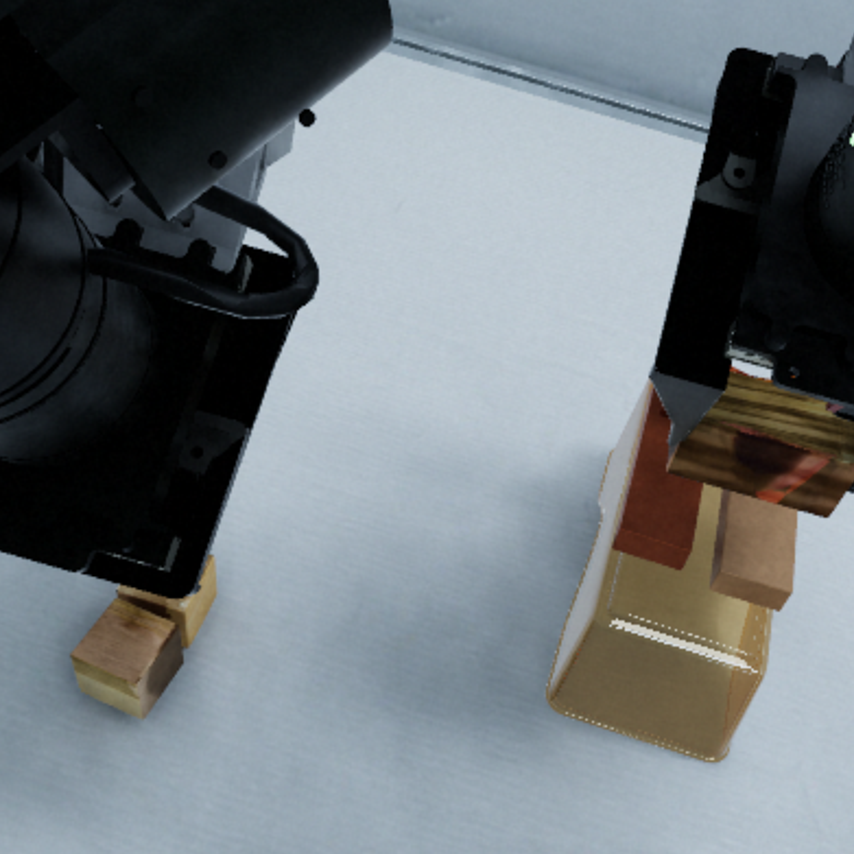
<question>The brown wood cube near (108, 651): how wide?
[A] 2.0cm
[B] 3.8cm
[C] 1.0cm
[D] 0.5cm</question>
<answer>[B] 3.8cm</answer>
